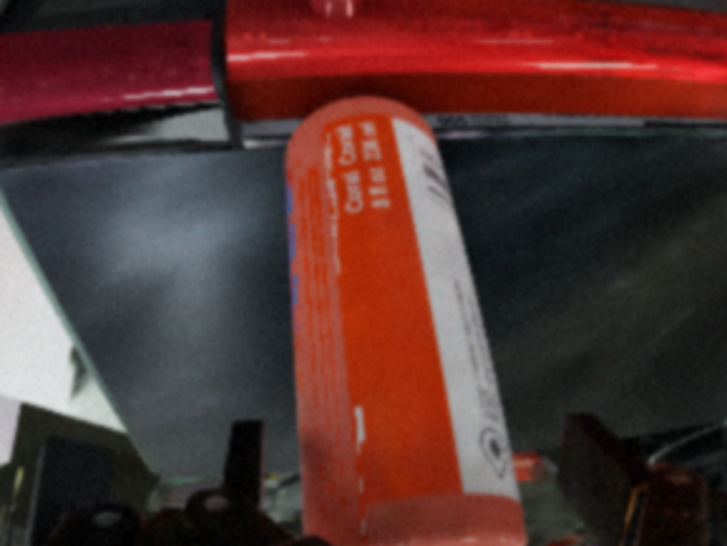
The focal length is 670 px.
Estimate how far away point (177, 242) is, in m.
0.26
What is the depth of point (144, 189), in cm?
23.3
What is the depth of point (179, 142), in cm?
21.6
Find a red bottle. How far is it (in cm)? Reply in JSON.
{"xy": [396, 288], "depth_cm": 15.6}
